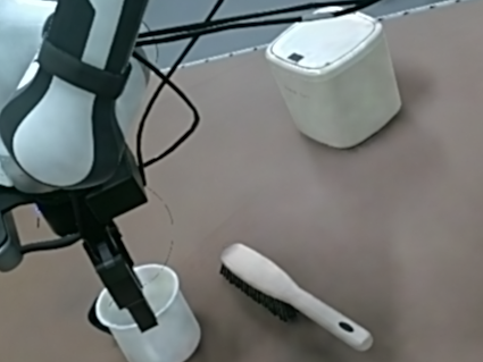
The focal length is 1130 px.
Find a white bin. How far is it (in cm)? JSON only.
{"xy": [329, 73], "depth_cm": 137.5}
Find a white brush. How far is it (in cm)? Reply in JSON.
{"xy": [243, 269], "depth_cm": 127.6}
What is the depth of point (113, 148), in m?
0.89
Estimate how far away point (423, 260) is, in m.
1.27
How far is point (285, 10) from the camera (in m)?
0.83
